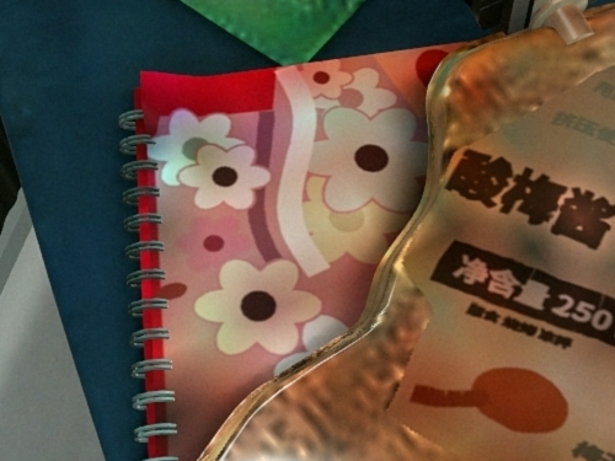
Prompt: If I'm looking through this camera, how far away is point (x=123, y=84) (inches)? Number only.
Response: 12.7

Prompt: What distance separates point (x=138, y=268) from the camera (inches)? Number only.
Response: 11.4

Prompt: Depth reading at point (x=349, y=84) (inches)? Number only.
Response: 12.0

